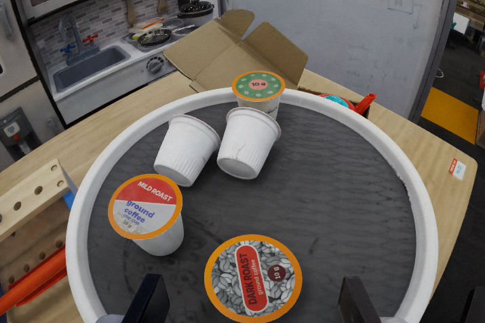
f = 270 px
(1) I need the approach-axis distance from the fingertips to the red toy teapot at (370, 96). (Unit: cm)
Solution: 37.0
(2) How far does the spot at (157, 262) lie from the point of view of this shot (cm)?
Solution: 16.8
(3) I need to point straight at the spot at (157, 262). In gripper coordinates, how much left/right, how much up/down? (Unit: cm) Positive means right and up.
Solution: [-7.0, -3.5]
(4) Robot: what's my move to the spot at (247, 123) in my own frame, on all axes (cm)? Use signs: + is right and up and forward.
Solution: [-0.7, +5.4, +11.3]
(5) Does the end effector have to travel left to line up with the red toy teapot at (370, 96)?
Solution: No.
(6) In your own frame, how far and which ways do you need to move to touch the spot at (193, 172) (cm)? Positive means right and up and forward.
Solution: [-4.8, +1.9, +9.6]
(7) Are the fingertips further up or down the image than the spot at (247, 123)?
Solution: Down.
